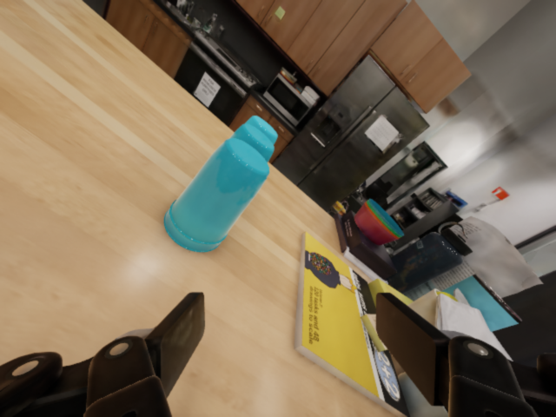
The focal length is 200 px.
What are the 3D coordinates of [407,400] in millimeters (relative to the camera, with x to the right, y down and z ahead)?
(176, 262, 278)

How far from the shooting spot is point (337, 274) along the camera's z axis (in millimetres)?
385

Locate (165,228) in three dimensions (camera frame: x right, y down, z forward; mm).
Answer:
(-122, 22, 221)

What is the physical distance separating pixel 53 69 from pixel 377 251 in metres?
0.660

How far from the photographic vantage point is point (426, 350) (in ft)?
0.219

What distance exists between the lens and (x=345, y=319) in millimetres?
308

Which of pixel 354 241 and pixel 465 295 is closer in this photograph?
pixel 465 295

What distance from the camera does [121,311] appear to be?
0.152 meters

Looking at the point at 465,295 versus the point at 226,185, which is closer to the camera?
the point at 226,185

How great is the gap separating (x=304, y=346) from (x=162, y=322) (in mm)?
198

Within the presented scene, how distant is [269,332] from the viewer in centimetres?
22.2

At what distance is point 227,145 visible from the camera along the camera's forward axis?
7.23 inches

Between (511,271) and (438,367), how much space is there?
0.585 metres

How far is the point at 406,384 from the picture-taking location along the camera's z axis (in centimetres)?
29.0

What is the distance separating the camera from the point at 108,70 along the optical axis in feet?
1.166

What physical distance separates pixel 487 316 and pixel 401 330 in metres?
0.433

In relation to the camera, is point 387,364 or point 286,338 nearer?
point 286,338
